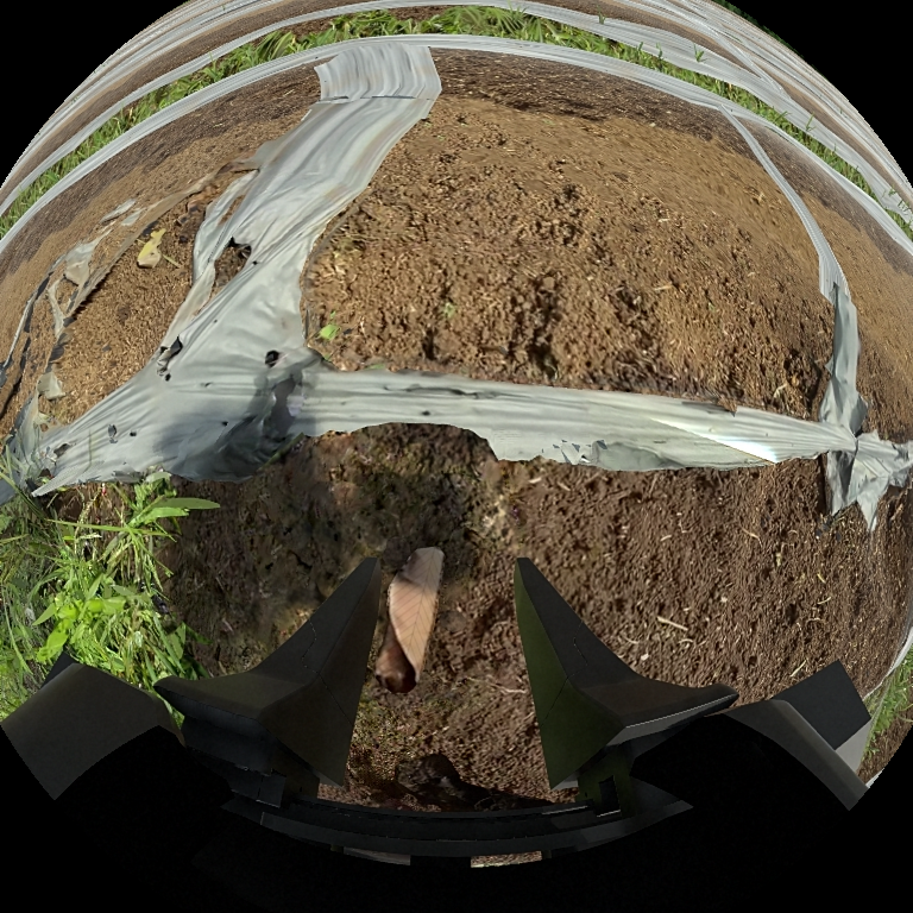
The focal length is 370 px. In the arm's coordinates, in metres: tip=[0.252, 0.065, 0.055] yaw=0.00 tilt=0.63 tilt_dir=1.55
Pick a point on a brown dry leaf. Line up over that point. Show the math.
Brown dry leaf: at (398, 669)
Going straight down, the gripper lands at: (448, 542)
Error right in the image: about -0.030 m
Error up in the image: about -0.077 m
Image right, in the arm's axes = (cos(yaw), sin(yaw)) = (cos(0.00), sin(0.00)) = (1.000, 0.000)
Image up, in the arm's axes = (-sin(yaw), cos(yaw)) = (0.000, 1.000)
Move = error right * image right + error up * image up = -0.030 * (1.000, 0.000) + (-0.077) * (0.000, 1.000) = (-0.030, -0.077) m
Goal = tip + move = (0.252, 0.065) + (-0.030, -0.077) = (0.222, -0.012) m
Length of the move = sqrt((-0.030)^2 + (-0.077)^2) = 0.083 m
Lined up to begin with (within 0.02 m)? 0.083 >= 0.02, so no
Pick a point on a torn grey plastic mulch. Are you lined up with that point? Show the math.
Torn grey plastic mulch: at (240, 375)
Going straight down, the gripper lands at: (448, 542)
Error right in the image: about -0.122 m
Error up in the image: about 0.093 m
Image right, in the arm's axes = (cos(yaw), sin(yaw)) = (cos(0.00), sin(0.00)) = (1.000, 0.000)
Image up, in the arm's axes = (-sin(yaw), cos(yaw)) = (0.000, 1.000)
Move = error right * image right + error up * image up = -0.122 * (1.000, 0.000) + 0.093 * (0.000, 1.000) = (-0.122, 0.093) m
Goal = tip + move = (0.252, 0.065) + (-0.122, 0.093) = (0.130, 0.158) m
Length of the move = sqrt((-0.122)^2 + 0.093^2) = 0.153 m
Lined up (within 0.02 m)? 0.153 >= 0.02, so no
